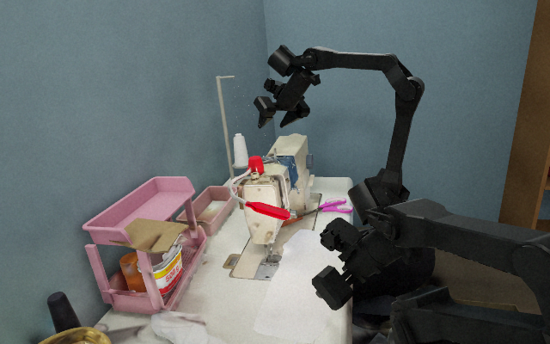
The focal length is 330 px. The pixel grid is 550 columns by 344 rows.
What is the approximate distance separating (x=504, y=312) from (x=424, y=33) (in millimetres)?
1811

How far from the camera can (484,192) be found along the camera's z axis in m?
2.048

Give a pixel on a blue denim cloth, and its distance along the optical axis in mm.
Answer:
(291, 168), 876 mm

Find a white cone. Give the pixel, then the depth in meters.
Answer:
[241, 148], 1.258 meters

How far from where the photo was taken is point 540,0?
161.3 cm

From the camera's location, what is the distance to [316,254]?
0.838 meters

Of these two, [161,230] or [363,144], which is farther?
[363,144]

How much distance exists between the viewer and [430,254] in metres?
1.622

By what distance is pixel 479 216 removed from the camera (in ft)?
6.928

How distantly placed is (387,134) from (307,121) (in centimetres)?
51.1

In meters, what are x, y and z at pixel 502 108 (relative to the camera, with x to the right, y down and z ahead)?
(1.291, -0.359, 1.854)

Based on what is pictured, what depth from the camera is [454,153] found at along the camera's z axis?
2.004 meters

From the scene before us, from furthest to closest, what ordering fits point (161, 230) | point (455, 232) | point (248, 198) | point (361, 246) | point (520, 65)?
point (520, 65)
point (248, 198)
point (161, 230)
point (361, 246)
point (455, 232)

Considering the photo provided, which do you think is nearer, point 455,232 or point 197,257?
point 455,232

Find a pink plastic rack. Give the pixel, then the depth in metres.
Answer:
[158,197], 0.847 metres

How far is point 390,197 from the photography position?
848 mm

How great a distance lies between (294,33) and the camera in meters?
1.958

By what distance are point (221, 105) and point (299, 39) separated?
38.71 inches

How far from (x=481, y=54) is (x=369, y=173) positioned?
2.970 ft

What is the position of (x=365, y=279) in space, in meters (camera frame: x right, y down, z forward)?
(0.154, 0.182, 0.555)
